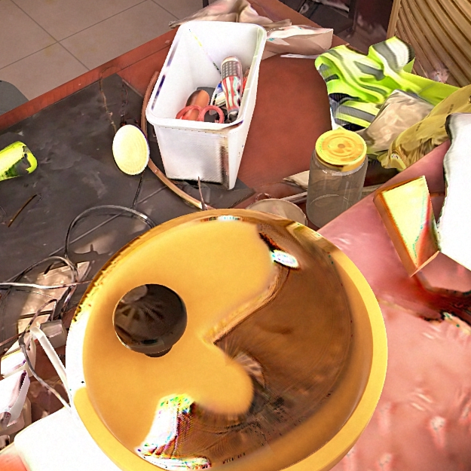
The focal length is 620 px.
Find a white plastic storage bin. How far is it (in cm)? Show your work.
Location: (201, 50)
Edges: (187, 185), (215, 21)
Size in pixels = sqrt((215 - 187)**2 + (185 - 21)**2) = 166 px
True size ~ 27.4 cm
Depth = focal length * true size / size in pixels = 620 * 27.4 / 166 = 102.3 cm
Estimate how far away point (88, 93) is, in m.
1.15
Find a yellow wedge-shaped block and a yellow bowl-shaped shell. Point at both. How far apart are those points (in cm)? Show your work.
Yellow wedge-shaped block: pixel (404, 222), depth ~ 62.7 cm
Yellow bowl-shaped shell: pixel (280, 283), depth ~ 59.3 cm
Difference across the image ~ 14.3 cm
Depth difference = 62.7 - 59.3 = 3.4 cm
Distance = sqrt(difference across the image**2 + depth difference**2) = sqrt(14.3**2 + 3.4**2) = 14.7 cm
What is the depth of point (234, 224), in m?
0.58
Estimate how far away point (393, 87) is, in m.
1.04
